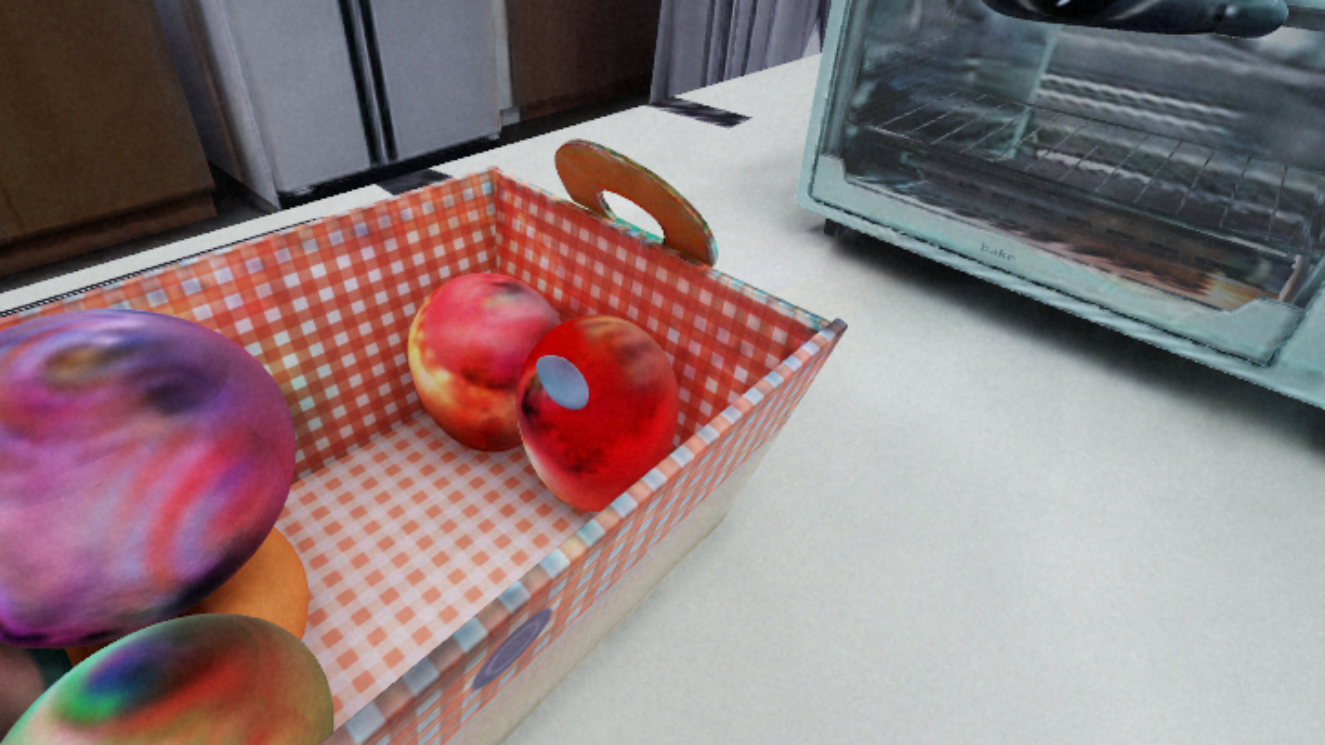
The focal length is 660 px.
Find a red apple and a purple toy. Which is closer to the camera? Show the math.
Red apple: at (609, 383), depth ≈ 21.4 cm
Purple toy: at (8, 529), depth ≈ 11.9 cm
Depths: 11.9 < 21.4
Closer: purple toy
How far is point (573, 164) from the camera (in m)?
0.25
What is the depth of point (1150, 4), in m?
0.27
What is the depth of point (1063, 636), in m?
0.23
